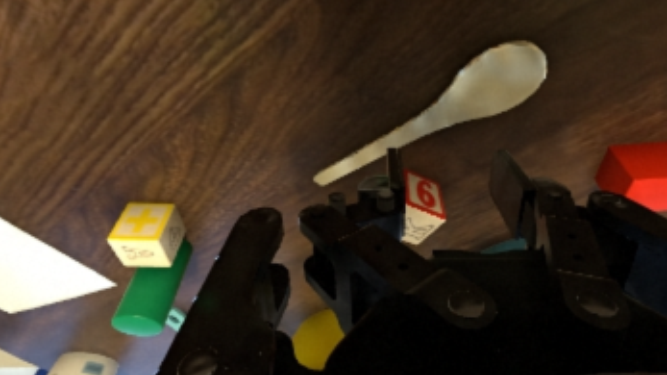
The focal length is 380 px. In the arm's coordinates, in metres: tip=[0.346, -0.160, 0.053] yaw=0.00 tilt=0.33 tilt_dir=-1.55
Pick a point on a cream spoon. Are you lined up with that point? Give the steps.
Cream spoon: pixel (500, 79)
Where the gripper would land: (432, 124)
Offset right in the picture ≈ 0.033 m
Offset up in the picture ≈ 0.024 m
Picture right, in the arm's axes = (cos(yaw), sin(yaw)) = (cos(0.00), sin(0.00)) = (1.000, 0.000)
Picture up, in the arm's axes = (-sin(yaw), cos(yaw)) = (0.000, 1.000)
Move = offset right · picture right + offset up · picture up = 0.033 · (1.000, 0.000) + 0.024 · (0.000, 1.000) = (0.033, 0.024) m
Goal = tip + move = (0.346, -0.160) + (0.033, 0.024) = (0.379, -0.136) m
Distance to move = √(0.033² + 0.024²) = 0.041 m
Lined up (within 0.02 m)? 0.041 ≥ 0.02, so no
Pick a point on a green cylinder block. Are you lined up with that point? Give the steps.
Green cylinder block: pixel (160, 295)
Where the gripper would land: (432, 124)
Offset right in the picture ≈ -0.167 m
Offset up in the picture ≈ -0.108 m
Picture right, in the arm's axes = (cos(yaw), sin(yaw)) = (cos(0.00), sin(0.00)) = (1.000, 0.000)
Picture up, in the arm's axes = (-sin(yaw), cos(yaw)) = (0.000, 1.000)
Move = offset right · picture right + offset up · picture up = -0.167 · (1.000, 0.000) + (-0.108) · (0.000, 1.000) = (-0.167, -0.108) m
Goal = tip + move = (0.346, -0.160) + (-0.167, -0.108) = (0.179, -0.268) m
Distance to move = √((-0.167)² + (-0.108)²) = 0.199 m
Lined up (within 0.02 m)? 0.199 ≥ 0.02, so no
